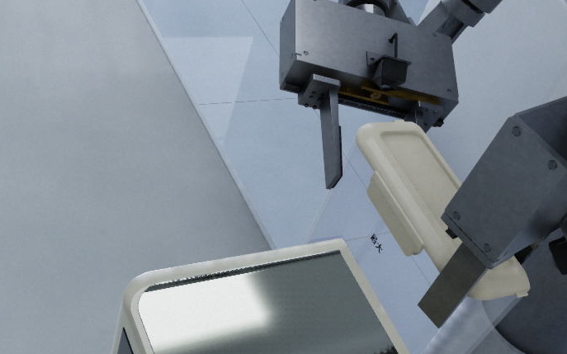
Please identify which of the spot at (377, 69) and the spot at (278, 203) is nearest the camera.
the spot at (377, 69)
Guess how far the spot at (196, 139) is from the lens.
100.9 centimetres
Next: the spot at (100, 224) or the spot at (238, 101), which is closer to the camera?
the spot at (100, 224)
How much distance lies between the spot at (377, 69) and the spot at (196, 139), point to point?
40.9 centimetres
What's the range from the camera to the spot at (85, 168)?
91.7 centimetres
